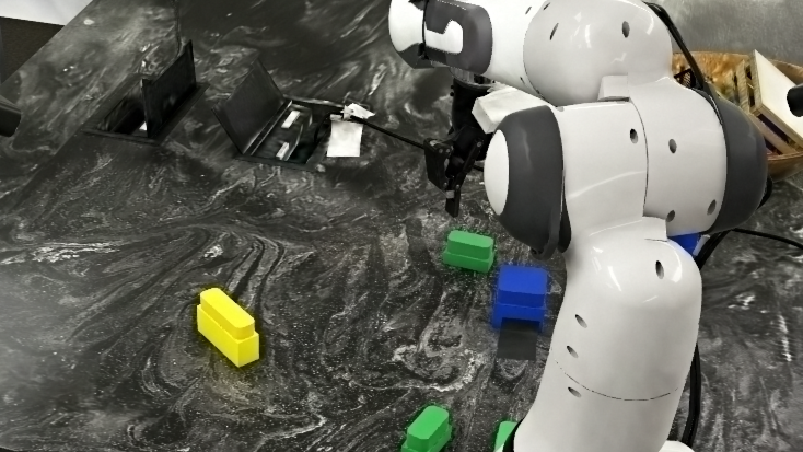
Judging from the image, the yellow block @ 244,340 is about 0.10 m long.
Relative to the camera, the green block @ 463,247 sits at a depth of 1.82 m.
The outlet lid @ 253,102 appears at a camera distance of 2.16 m.
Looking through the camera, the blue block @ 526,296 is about 1.69 m away.
